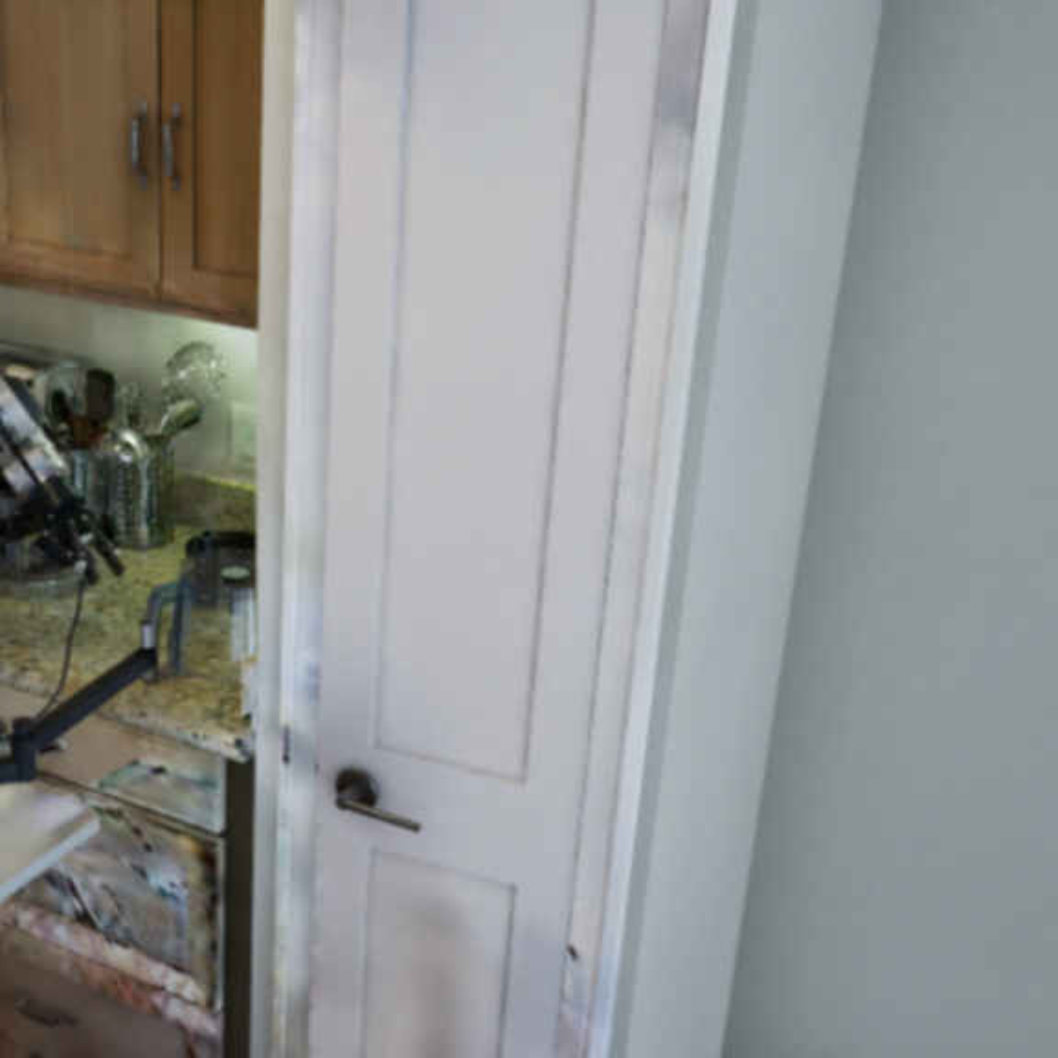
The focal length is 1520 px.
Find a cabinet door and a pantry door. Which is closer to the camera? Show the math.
Cabinet door: at (43, 202), depth ~ 242.6 cm
Pantry door: at (495, 258), depth ~ 172.3 cm
Compare the depths: 172.3 < 242.6
Answer: pantry door
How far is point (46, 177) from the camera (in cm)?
240.8
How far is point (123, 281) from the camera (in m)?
2.386
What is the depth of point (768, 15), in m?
1.560
